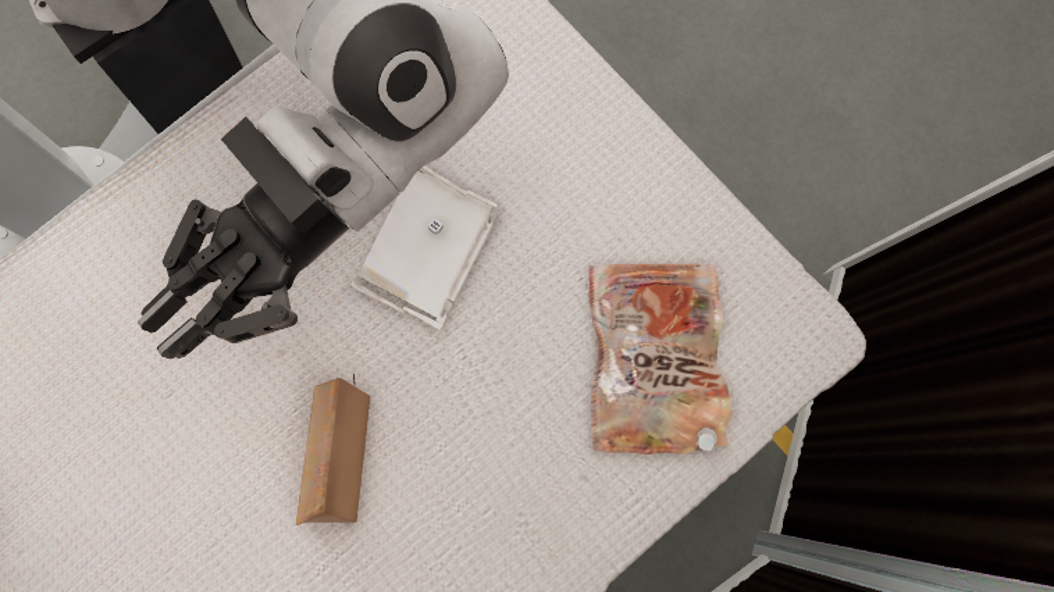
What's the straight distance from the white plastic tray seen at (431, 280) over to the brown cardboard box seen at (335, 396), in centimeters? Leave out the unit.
17.1

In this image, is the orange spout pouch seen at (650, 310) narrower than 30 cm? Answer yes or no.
yes

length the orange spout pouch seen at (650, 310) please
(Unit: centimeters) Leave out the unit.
18.2

